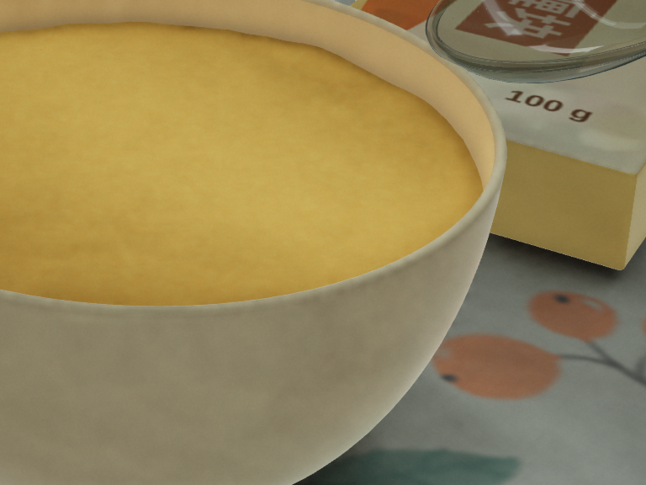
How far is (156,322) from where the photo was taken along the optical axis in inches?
13.43

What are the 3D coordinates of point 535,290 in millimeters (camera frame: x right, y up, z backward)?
(40, -9, -464)

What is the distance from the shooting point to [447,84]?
16.35 inches

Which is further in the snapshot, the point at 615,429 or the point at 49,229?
the point at 615,429

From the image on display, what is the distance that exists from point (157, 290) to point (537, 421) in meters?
0.090

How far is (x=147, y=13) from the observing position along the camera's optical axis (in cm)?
44.2

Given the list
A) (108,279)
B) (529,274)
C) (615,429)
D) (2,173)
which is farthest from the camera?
(529,274)

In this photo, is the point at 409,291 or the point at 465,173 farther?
the point at 465,173

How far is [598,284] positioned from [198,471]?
12.8 cm

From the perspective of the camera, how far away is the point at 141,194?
389 mm

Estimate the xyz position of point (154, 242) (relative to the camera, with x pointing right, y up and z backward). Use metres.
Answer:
(-0.026, 0.000, -0.377)

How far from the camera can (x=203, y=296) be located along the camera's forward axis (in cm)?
36.3

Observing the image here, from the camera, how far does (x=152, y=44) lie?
1.431 feet

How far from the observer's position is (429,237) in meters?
0.382

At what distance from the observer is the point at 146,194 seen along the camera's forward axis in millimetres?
390

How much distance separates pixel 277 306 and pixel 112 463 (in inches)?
1.48

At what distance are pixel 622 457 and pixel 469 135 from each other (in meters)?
0.061

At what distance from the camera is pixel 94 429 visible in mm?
355

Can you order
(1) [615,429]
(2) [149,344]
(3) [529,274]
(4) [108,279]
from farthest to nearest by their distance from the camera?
(3) [529,274] → (1) [615,429] → (4) [108,279] → (2) [149,344]

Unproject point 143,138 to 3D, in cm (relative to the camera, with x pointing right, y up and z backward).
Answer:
(-3.0, 1.7, -40.8)

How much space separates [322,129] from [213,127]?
1.8cm

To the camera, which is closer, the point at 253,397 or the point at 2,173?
the point at 253,397

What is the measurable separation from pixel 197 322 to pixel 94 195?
0.174 feet
